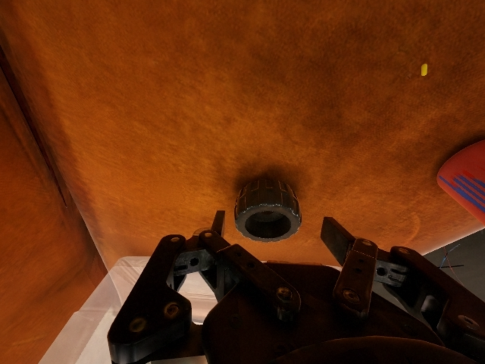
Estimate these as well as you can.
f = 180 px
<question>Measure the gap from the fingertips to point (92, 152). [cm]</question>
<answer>Estimated at 17.3cm.</answer>
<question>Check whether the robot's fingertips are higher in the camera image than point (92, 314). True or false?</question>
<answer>True.</answer>
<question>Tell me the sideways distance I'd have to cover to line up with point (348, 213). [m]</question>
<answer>Estimate: 0.085m to the right.</answer>
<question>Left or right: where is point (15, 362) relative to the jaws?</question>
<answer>I'm going with left.</answer>
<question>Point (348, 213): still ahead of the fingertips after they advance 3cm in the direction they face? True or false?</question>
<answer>false</answer>
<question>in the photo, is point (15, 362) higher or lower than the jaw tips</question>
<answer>Point (15, 362) is lower in the photo.</answer>
